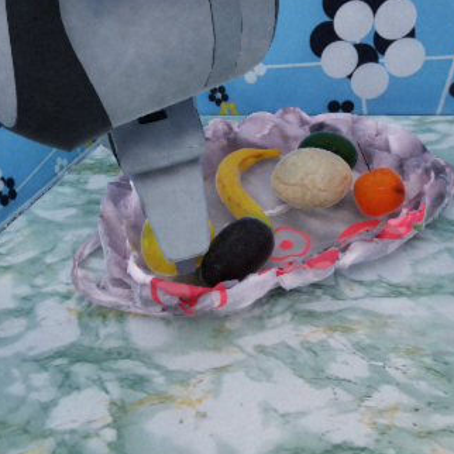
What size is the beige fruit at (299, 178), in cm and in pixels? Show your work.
Real size ≈ 8.8 cm
Opposite edges: (270, 178), (352, 178)
Size in the image = 352 − 270 = 82 px
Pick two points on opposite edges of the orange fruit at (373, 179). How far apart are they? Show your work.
Real size ≈ 4.7 cm
Opposite edges: (356, 202), (384, 166)
Size in the image = √((384 − 356)² + (202 − 166)²) = 46 px
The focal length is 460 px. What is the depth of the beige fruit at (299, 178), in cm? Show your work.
Distance from the camera = focal length × real size / size in the image = 460 × 8.8 / 82 = 49.4 cm
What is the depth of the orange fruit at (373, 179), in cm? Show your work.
Distance from the camera = focal length × real size / size in the image = 460 × 4.7 / 46 = 47.0 cm
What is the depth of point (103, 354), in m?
0.41
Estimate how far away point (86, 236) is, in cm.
56.2
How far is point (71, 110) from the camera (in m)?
0.22
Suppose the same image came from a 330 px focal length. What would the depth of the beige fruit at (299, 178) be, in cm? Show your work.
Distance from the camera = focal length × real size / size in the image = 330 × 8.8 / 82 = 35.4 cm
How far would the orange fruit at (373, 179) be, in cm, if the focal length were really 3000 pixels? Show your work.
Distance from the camera = focal length × real size / size in the image = 3000 × 4.7 / 46 = 306.5 cm
